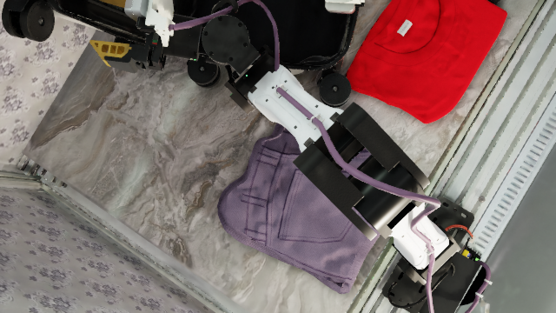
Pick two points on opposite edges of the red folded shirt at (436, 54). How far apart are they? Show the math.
Real span ≈ 20.1 cm
Endpoints: (377, 19), (473, 76)
Span in the image = √((473 − 377)² + (76 − 19)²) = 112 px
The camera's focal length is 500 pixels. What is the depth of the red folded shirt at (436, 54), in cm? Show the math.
Depth = focal length × real span ÷ span in the image = 500 × 20.1 ÷ 112 = 89.7 cm
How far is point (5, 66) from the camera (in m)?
0.879
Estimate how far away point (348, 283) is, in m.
0.870
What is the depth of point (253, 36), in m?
0.951
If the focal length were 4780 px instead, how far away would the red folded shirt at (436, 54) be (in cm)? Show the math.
Depth = focal length × real span ÷ span in the image = 4780 × 20.1 ÷ 112 = 857.8 cm
